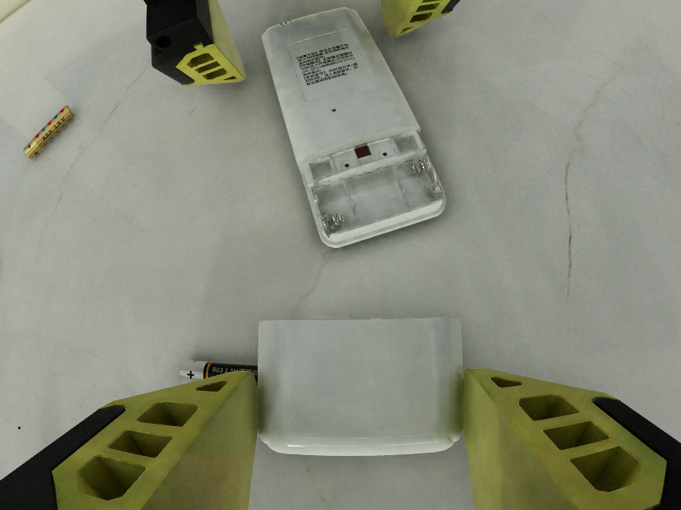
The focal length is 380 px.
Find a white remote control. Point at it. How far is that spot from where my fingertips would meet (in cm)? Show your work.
Where the fingertips would meet: at (360, 380), depth: about 9.7 cm
White remote control: at (382, 146), depth: about 15.3 cm
Forward = object depth - fingertip depth = 15.3 - 9.7 = 5.6 cm
Right of the fingertips: about 1.1 cm
Down from the fingertips: about -7.6 cm
Distance = sqrt(forward^2 + right^2 + down^2) = sqrt(5.6^2 + 1.1^2 + (-7.6)^2) = 9.5 cm
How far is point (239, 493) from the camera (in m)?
0.073
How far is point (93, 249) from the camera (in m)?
0.164
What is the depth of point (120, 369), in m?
0.144
